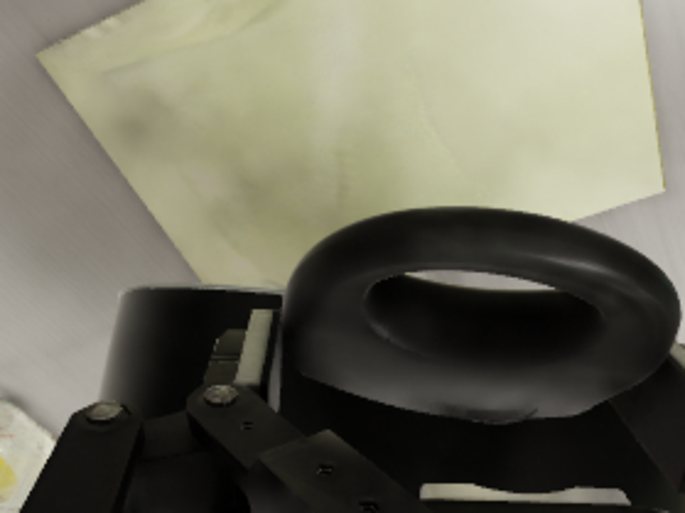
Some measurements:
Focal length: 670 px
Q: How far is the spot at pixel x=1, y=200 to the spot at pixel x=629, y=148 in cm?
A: about 36.0 centimeters
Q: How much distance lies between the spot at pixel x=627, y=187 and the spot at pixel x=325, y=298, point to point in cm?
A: about 31.2 centimeters
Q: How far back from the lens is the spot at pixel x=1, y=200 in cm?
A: about 38.7 centimeters
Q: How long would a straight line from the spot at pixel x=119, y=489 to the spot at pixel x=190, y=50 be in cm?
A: about 28.2 centimeters
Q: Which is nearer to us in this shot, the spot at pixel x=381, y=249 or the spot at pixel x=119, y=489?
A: the spot at pixel x=119, y=489
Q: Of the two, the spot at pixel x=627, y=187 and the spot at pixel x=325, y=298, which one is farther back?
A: the spot at pixel x=627, y=187
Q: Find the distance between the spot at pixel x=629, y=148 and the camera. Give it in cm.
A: about 37.4 centimeters
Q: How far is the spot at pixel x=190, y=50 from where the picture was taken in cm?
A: about 33.3 centimeters
